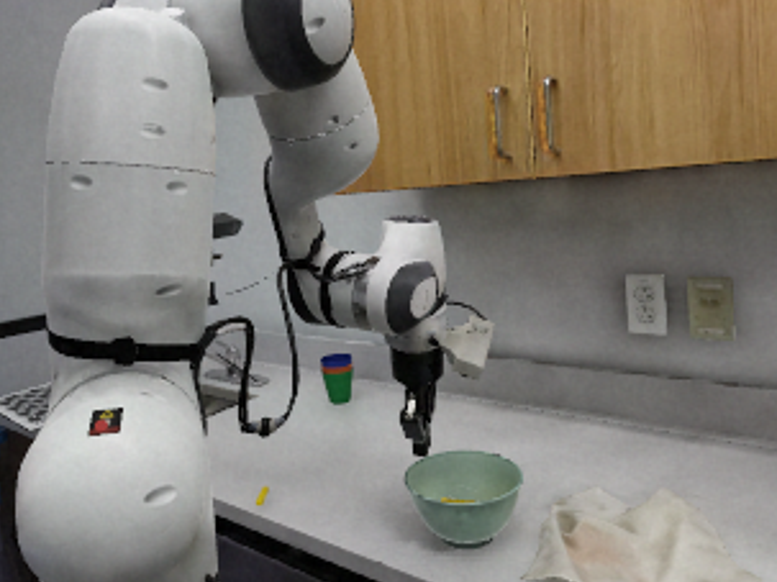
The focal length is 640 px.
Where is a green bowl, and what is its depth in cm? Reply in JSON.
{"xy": [444, 475], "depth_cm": 97.4}
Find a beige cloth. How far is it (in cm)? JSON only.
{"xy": [585, 534], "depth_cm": 84.2}
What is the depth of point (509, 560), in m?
0.841
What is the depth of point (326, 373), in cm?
149.4
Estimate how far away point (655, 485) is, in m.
1.000
